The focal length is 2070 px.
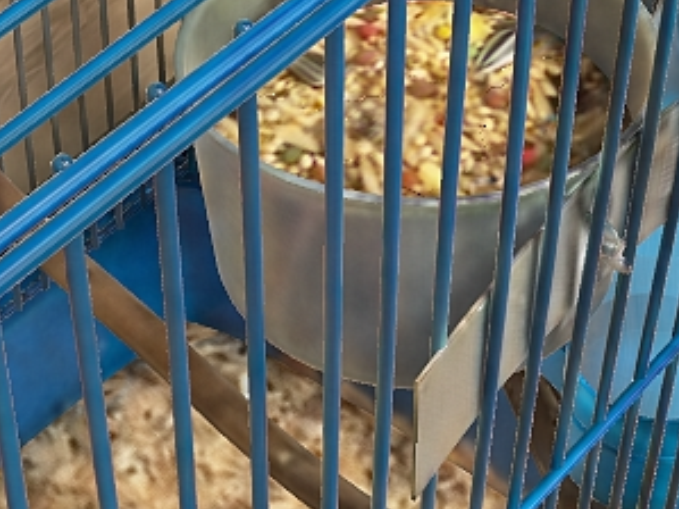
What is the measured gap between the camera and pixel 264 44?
0.24 m

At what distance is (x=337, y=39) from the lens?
258mm

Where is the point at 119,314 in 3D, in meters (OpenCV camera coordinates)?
(-0.065, 0.018, 0.613)

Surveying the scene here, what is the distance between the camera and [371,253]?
1.178 feet

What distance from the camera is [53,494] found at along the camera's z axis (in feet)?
2.89

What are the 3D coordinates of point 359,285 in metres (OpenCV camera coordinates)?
(0.004, 0.005, 0.366)

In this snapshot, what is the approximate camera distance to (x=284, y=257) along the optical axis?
1.214 ft

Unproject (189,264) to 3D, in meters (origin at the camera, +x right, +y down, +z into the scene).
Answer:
(-0.068, 0.005, 0.934)

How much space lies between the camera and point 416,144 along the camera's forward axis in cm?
38.9

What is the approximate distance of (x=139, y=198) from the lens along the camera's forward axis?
0.90 m

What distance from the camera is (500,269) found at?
33.5 centimetres

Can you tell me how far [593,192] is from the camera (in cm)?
36.1
